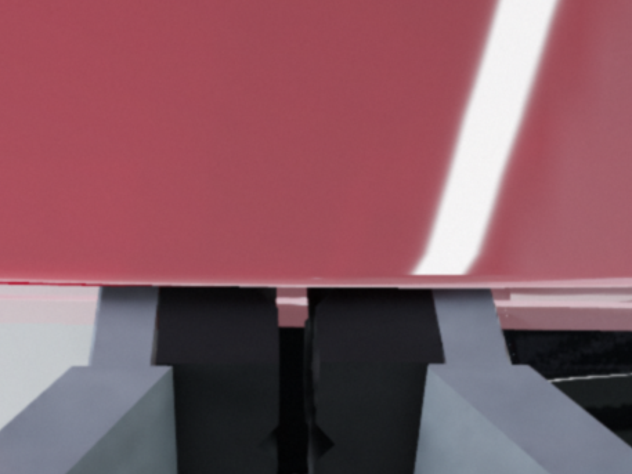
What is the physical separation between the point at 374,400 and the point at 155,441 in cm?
1.7

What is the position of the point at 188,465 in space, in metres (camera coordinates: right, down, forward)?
(-0.010, 0.018, 0.099)

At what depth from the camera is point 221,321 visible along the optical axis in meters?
0.096

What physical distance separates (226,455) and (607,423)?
0.411 ft

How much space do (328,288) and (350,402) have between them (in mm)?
10

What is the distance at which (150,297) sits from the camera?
3.85 inches

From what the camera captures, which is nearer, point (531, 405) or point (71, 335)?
point (531, 405)

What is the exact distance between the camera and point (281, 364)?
0.229m

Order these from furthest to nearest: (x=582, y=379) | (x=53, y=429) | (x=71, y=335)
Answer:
(x=71, y=335) > (x=582, y=379) > (x=53, y=429)

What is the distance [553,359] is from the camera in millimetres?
201

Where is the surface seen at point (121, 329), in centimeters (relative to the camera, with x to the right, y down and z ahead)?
(-1.5, 0.7, 9.5)

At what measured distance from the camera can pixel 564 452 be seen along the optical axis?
8.5 centimetres

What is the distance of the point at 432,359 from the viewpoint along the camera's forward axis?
0.093m

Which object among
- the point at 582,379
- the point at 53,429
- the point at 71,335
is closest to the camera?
the point at 53,429

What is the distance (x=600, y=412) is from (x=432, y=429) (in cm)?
11.8

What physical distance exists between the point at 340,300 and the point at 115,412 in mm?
21

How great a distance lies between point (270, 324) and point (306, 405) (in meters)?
0.017

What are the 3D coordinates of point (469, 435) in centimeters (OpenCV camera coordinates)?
(1.1, 1.5, 9.1)

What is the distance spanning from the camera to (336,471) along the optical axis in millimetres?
100

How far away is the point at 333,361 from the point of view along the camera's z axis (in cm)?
9.3

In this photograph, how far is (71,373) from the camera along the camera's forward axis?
3.55 inches

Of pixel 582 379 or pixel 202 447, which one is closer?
pixel 202 447
